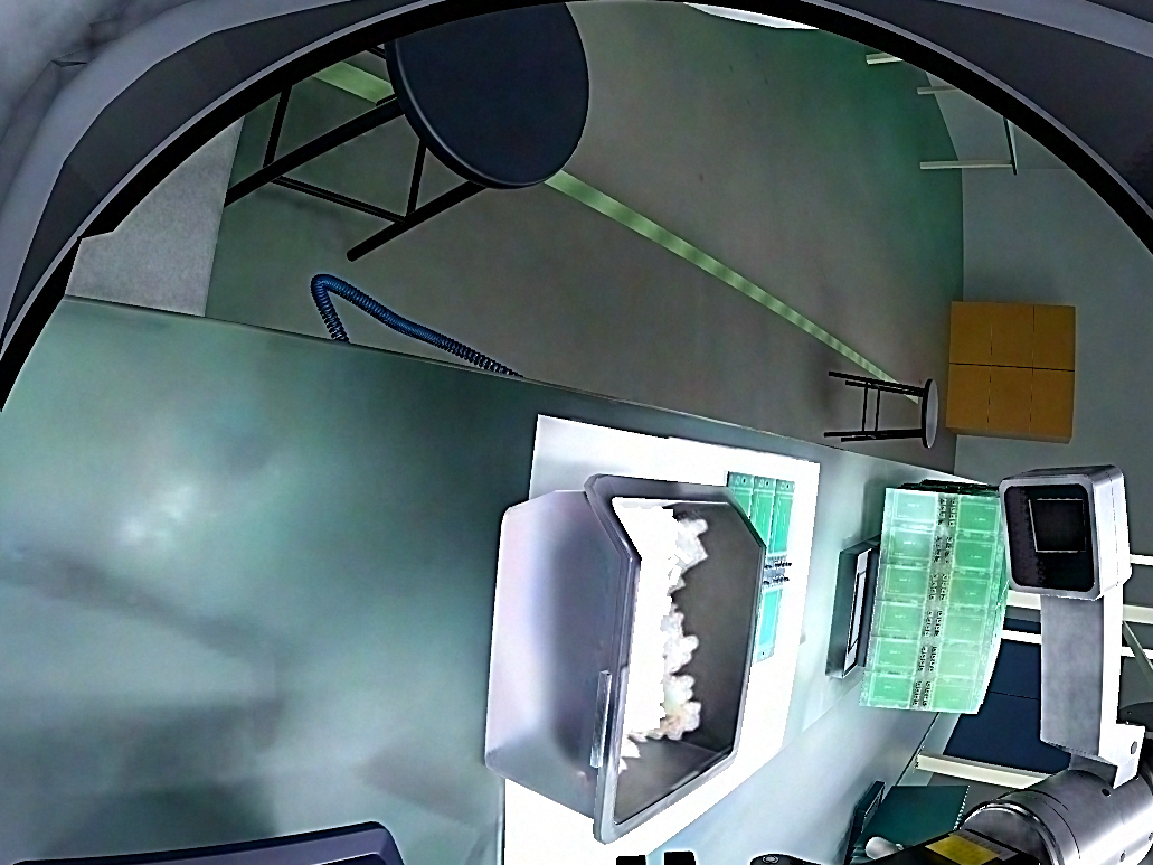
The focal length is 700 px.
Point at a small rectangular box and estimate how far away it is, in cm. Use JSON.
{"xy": [853, 580], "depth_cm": 74.8}
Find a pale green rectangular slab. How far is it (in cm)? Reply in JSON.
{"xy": [922, 560], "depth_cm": 78.8}
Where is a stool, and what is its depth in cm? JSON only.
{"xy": [522, 125], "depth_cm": 67.9}
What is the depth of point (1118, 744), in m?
0.210
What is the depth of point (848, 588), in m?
0.752
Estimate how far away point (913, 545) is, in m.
0.790
